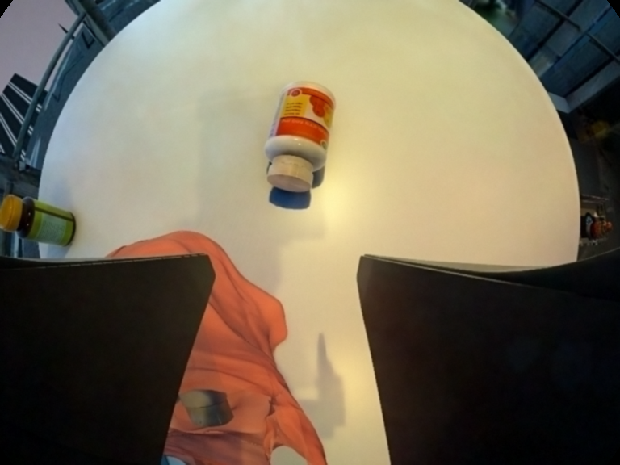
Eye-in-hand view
**Question:** How far forward until the jaws are level with the yellow capped bottle seen at column 48, row 228 in centimeters? Use a full sentence.
**Answer:** Counting only the direction the gripper points, the yellow capped bottle seen at column 48, row 228 is ahead of the jaw tips by 9.1 cm.

**Question:** Tell the distance of the fingers tips to the surface at column 578, row 226. Use centimeters. Use a full sentence.
**Answer:** Right now, the surface at column 578, row 226 is 44.4 cm from the gripper tips.

**Question:** Which is nearer to the fingers' tips: the surface at column 316, row 276 or the surface at column 378, row 122? Use a full sentence.
**Answer:** Of the two candidates, the surface at column 316, row 276 and the surface at column 378, row 122, the one nearest the TCP is the surface at column 316, row 276.

**Question:** Which way should the end effector shift to line up with the yellow capped bottle seen at column 48, row 228, left or right? Use a full sentence.
**Answer:** Relative to my fingers, the yellow capped bottle seen at column 48, row 228 is on my left.

